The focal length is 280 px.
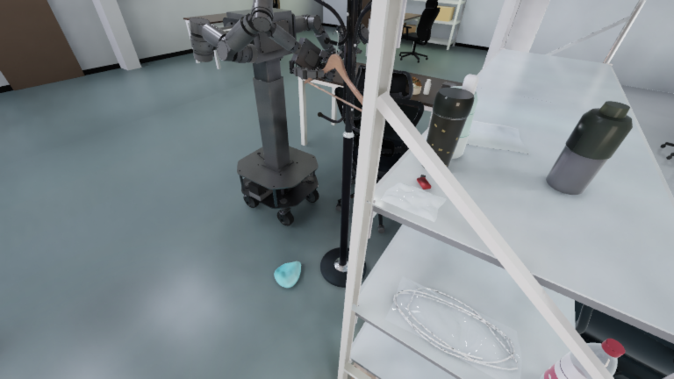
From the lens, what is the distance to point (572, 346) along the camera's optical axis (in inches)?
19.07

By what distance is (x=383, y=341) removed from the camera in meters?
1.209

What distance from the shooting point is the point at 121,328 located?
5.046 ft

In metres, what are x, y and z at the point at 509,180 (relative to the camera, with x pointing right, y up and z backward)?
(0.431, 0.023, -0.706)

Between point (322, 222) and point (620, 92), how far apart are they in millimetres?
1823

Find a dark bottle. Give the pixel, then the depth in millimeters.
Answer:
(601, 139), 575 millimeters

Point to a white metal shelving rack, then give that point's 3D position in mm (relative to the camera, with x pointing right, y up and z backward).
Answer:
[505, 246], at (284, -97, -475)

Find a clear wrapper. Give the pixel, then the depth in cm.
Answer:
(426,201), 61.9 cm

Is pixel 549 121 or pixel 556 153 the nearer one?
pixel 556 153

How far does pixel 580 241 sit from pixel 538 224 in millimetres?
73

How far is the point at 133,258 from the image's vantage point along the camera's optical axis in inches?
74.72

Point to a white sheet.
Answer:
(486,135)

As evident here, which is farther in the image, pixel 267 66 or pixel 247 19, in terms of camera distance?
pixel 267 66

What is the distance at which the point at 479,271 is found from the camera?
3.289 ft

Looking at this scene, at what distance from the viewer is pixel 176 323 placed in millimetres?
1571

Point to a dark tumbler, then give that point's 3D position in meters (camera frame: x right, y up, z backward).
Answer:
(450, 103), at (0.242, 0.184, -0.602)

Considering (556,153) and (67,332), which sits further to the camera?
(67,332)

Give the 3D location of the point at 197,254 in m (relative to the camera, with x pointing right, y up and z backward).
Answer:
(-0.955, -0.449, -1.939)

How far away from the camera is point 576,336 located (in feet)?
1.592

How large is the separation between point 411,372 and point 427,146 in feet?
3.382

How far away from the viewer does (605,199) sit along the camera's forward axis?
0.657m

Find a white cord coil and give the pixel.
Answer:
[457,340]

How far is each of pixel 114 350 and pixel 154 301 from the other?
0.281 m
